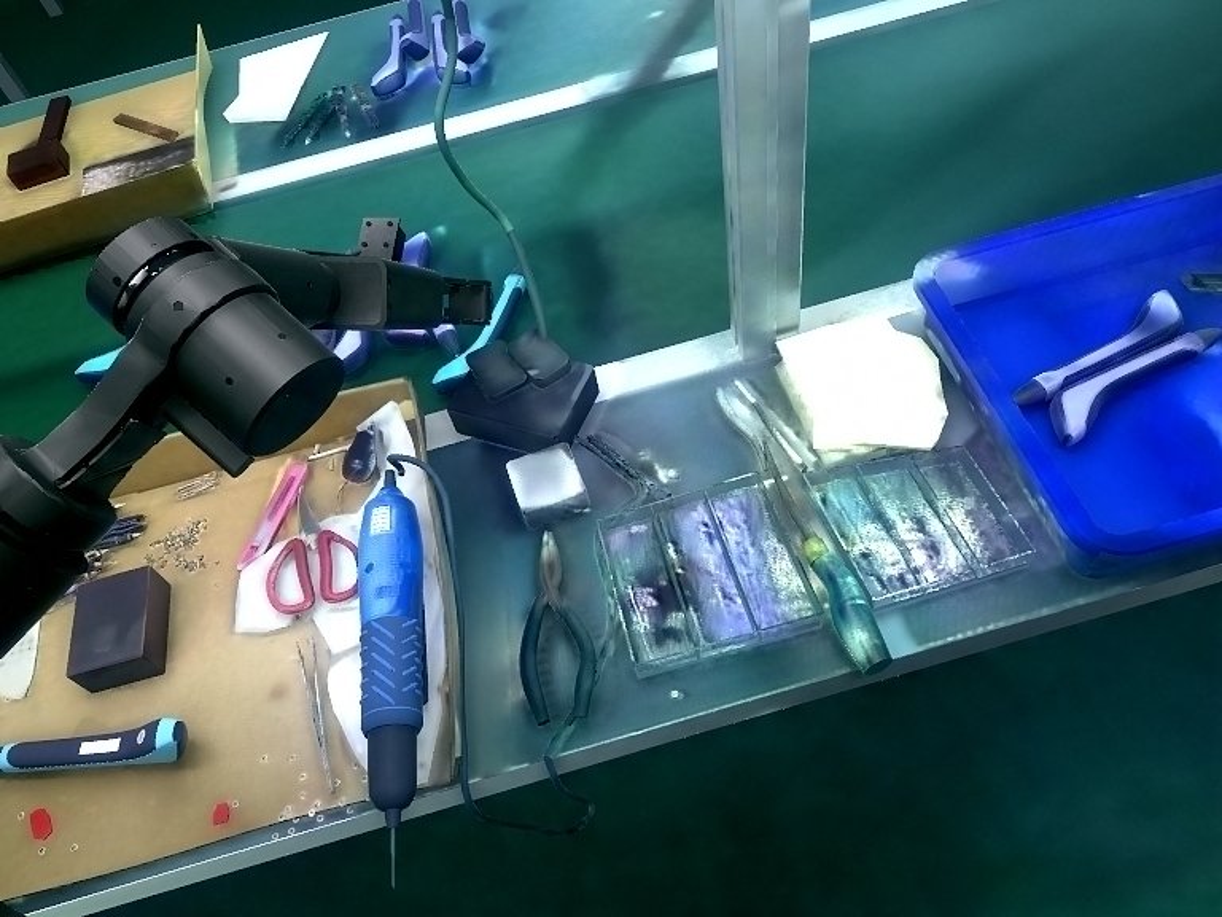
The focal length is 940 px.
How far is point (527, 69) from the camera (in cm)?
112.9
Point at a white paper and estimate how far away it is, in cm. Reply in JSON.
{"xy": [269, 86], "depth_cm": 117.6}
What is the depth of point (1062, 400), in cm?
71.7
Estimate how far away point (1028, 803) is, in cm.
125.0
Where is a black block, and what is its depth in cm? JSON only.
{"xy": [115, 615], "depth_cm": 70.9}
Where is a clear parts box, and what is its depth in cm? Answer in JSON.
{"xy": [976, 565], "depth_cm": 65.7}
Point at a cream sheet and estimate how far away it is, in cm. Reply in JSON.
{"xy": [882, 398], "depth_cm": 74.8}
